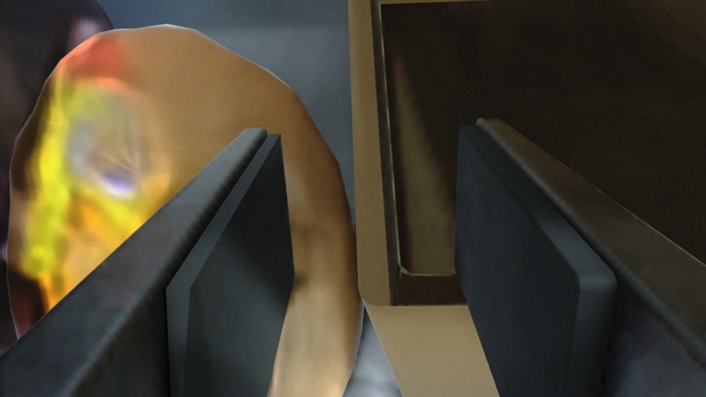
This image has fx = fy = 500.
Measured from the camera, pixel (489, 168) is 7 cm away.
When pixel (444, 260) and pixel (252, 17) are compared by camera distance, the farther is pixel (252, 17).
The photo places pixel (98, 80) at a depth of 13 cm.
